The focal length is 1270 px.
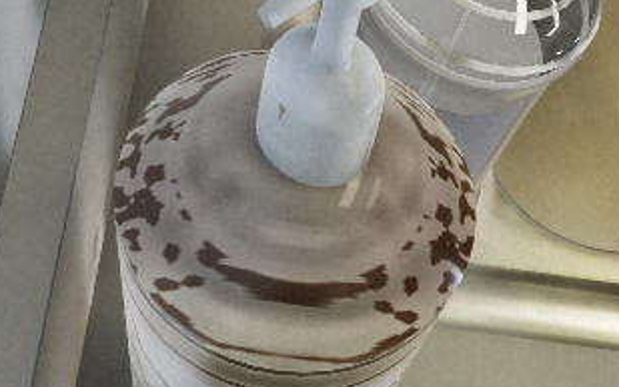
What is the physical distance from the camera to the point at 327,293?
0.265m

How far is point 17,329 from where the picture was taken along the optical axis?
33.7cm

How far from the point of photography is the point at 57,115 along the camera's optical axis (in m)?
0.371

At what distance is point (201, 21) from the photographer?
516 mm

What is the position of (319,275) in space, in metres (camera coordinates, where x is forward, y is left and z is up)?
(0.264, -0.002, -0.017)

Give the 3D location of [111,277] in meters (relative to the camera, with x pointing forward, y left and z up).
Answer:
(0.457, 0.071, -0.030)

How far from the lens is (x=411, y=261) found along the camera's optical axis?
27.2 centimetres

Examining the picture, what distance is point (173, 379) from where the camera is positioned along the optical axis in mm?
305

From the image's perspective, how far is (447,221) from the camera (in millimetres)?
281

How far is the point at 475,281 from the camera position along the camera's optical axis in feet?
1.541

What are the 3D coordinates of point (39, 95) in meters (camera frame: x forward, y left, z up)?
(0.374, 0.079, 0.028)

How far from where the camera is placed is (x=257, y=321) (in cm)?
26.6
